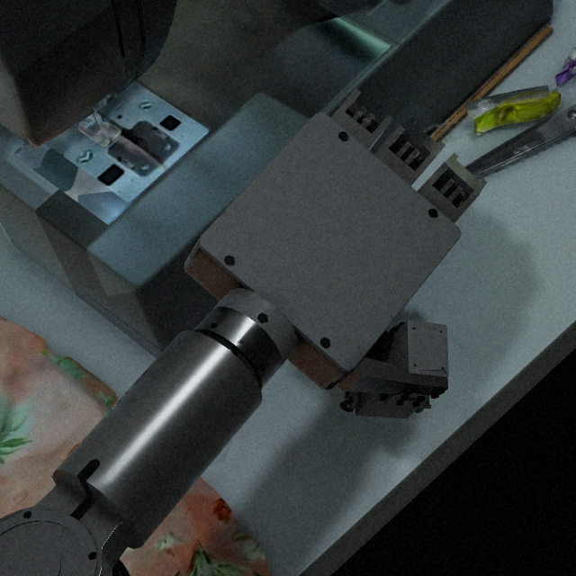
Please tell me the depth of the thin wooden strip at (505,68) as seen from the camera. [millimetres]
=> Approximately 937 millimetres.
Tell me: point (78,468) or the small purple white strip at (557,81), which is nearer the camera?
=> Point (78,468).
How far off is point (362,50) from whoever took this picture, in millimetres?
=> Approximately 836 millimetres.
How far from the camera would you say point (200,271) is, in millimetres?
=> Approximately 658 millimetres.
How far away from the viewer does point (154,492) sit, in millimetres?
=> Approximately 585 millimetres.
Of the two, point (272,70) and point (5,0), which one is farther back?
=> Point (272,70).
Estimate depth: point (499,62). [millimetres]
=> Approximately 928 millimetres.
